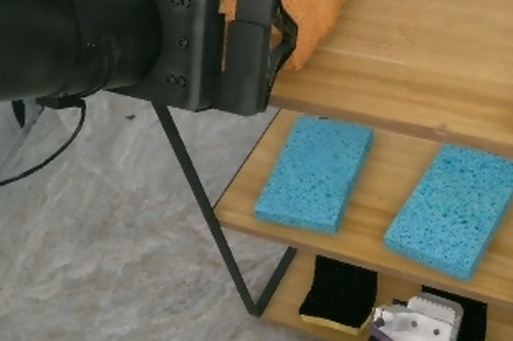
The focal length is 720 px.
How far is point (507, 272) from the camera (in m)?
0.570
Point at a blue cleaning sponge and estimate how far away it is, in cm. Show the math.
Pixel: (330, 161)
Edge pixels: (278, 159), (354, 189)
Span in the image = sqrt((354 - 278)^2 + (189 - 159)^2) = 82 px
True span ≈ 7.6 cm
Depth = focal length * true span / span in the image = 720 * 7.6 / 82 = 66.7 cm
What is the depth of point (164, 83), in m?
0.357
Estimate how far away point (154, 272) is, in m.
0.835
